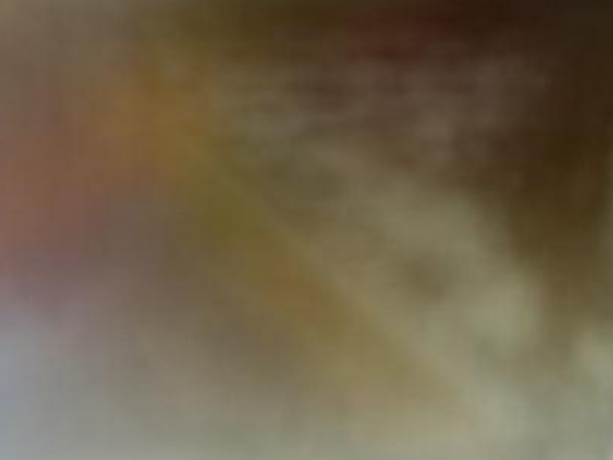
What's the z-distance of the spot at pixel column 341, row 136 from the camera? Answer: Measured from the camera, the spot at pixel column 341, row 136 is 34.8 cm away.
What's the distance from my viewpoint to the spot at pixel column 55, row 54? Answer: The range from the camera to the spot at pixel column 55, row 54 is 30.4 cm.
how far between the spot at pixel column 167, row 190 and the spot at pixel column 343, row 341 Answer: The estimated distance from the spot at pixel column 343, row 341 to the spot at pixel column 167, row 190 is 8.7 cm.
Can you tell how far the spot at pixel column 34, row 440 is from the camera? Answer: The depth of the spot at pixel column 34, row 440 is 34.0 cm.
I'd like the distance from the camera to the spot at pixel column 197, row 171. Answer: The distance from the camera to the spot at pixel column 197, row 171 is 33.2 cm.
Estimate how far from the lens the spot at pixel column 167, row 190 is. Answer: From the look of it, the spot at pixel column 167, row 190 is 33.0 cm from the camera.
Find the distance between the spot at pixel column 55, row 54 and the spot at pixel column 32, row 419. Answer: Measured in 3D, the distance from the spot at pixel column 55, row 54 to the spot at pixel column 32, row 419 is 11.3 cm.
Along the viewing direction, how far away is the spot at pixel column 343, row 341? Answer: The depth of the spot at pixel column 343, row 341 is 37.6 cm.
